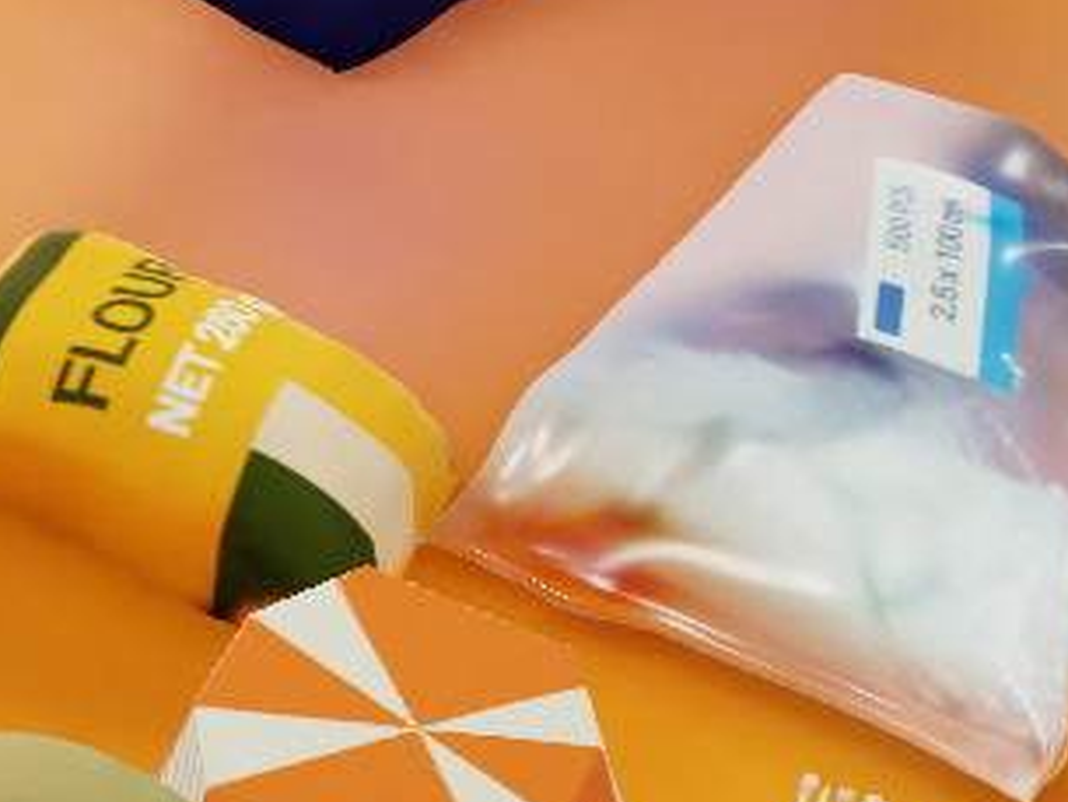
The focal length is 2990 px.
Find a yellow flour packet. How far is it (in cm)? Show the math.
Pixel: (225, 509)
Opposite edges: (119, 566), (257, 297)
Size in pixels = √((257 - 119)² + (566 - 297)²) = 302 px
Real size ≈ 8.6 cm
Depth = focal length · real size / size in pixels = 2990 · 8.6 / 302 = 85.1 cm
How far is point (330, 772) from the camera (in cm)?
67.4
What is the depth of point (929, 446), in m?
0.836
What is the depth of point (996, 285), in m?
0.865
